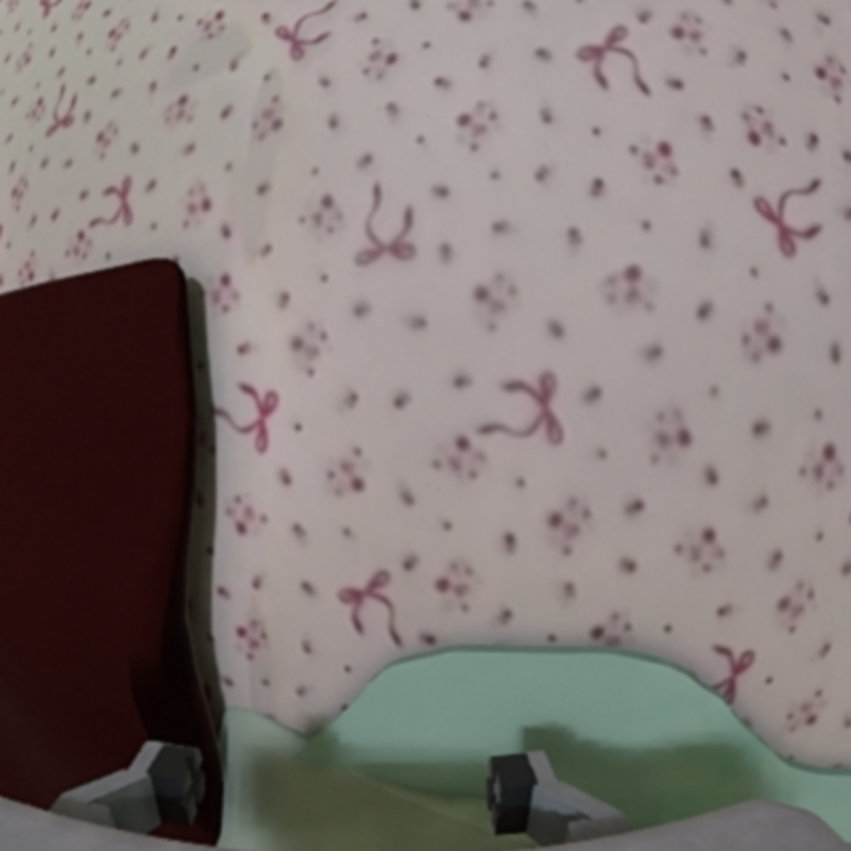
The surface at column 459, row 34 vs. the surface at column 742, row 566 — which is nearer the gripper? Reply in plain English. The surface at column 742, row 566 is nearer.
